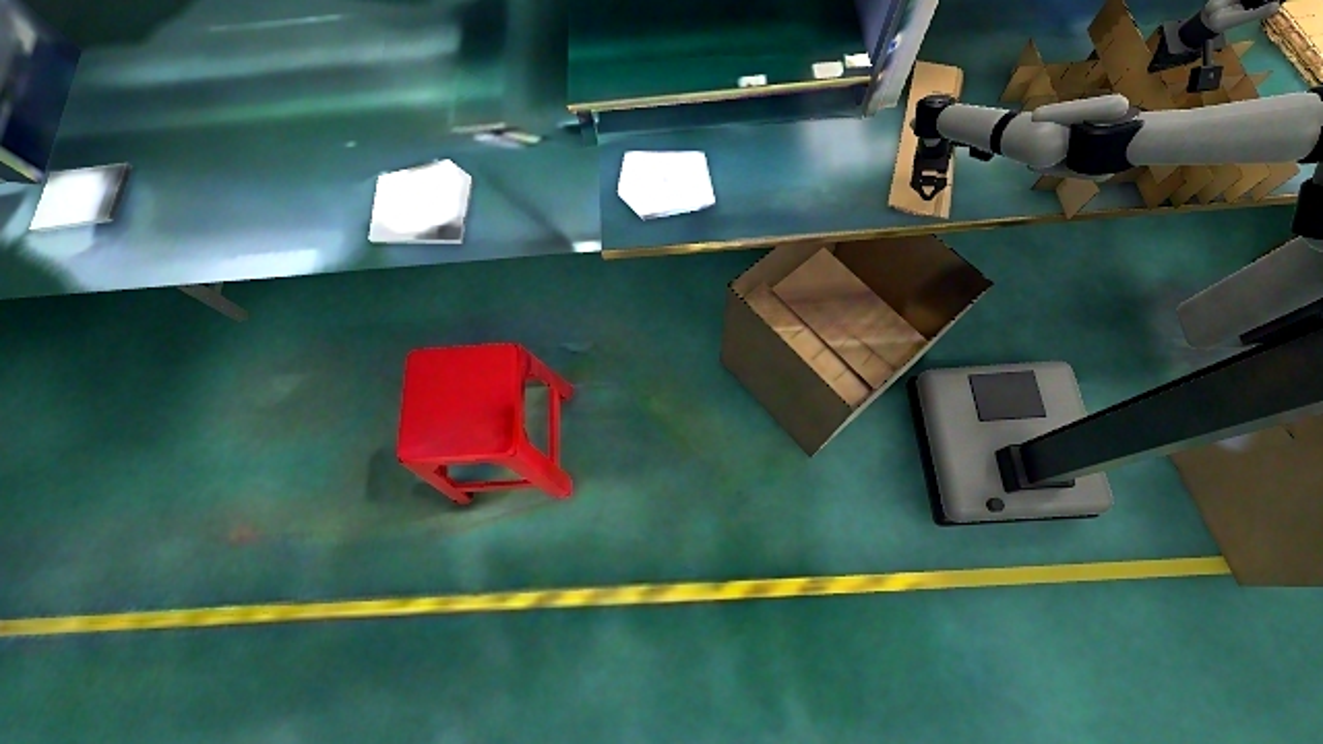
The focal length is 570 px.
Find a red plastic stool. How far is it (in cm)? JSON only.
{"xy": [459, 385], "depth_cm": 155.9}
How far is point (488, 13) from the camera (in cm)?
157.6
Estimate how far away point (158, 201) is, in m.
1.424
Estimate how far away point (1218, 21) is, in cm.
98.2
